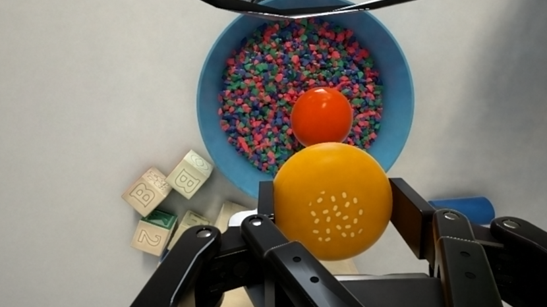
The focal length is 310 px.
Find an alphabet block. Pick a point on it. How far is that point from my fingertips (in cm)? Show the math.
Where the fingertips would meet: at (328, 193), depth ≈ 16.7 cm
Alphabet block: at (195, 175), depth ≈ 29.0 cm
Forward = object depth - fingertip depth = 29.0 - 16.7 = 12.3 cm
Right of the fingertips ≈ -10.3 cm
Down from the fingertips ≈ 1.6 cm
Distance = √(forward² + right² + down²) = √(12.3² + (-10.3)² + 1.6²) = 16.1 cm
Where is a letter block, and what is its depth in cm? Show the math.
Pixel: (157, 190)
Edge pixels: (136, 180), (159, 203)
Span in pixels = √((159 - 136)² + (203 - 180)²) = 33 px
Real span ≈ 3.0 cm
Distance from the camera = focal length · real span / span in pixels = 310 · 3.0 / 33 = 28.2 cm
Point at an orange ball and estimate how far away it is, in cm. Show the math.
Pixel: (313, 111)
Edge pixels: (290, 120), (352, 112)
Span in pixels = √((352 - 290)² + (120 - 112)²) = 63 px
Real span ≈ 4.8 cm
Distance from the camera = focal length · real span / span in pixels = 310 · 4.8 / 63 = 23.6 cm
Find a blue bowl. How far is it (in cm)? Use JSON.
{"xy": [401, 91], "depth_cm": 26.0}
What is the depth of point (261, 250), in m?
0.10
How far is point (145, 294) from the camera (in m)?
0.08
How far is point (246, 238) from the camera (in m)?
0.11
